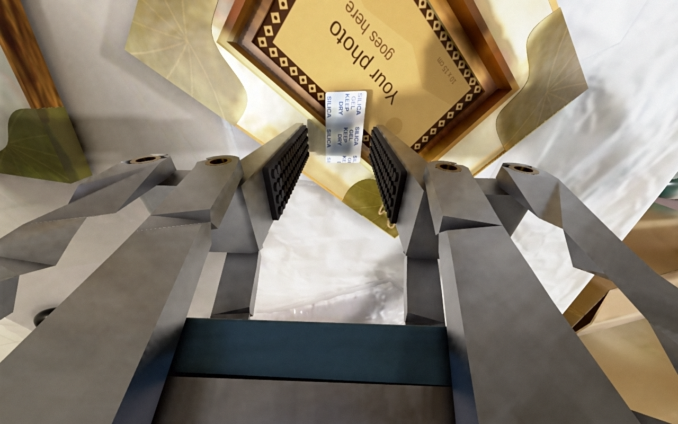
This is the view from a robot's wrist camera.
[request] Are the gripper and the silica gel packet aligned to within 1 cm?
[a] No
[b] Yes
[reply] [a] No
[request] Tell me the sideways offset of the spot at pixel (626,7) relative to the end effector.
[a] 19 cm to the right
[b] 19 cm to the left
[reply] [a] 19 cm to the right
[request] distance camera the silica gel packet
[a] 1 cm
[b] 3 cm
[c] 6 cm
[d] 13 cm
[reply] [d] 13 cm
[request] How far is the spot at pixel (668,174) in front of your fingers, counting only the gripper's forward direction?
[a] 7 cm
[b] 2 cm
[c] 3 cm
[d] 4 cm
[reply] [a] 7 cm
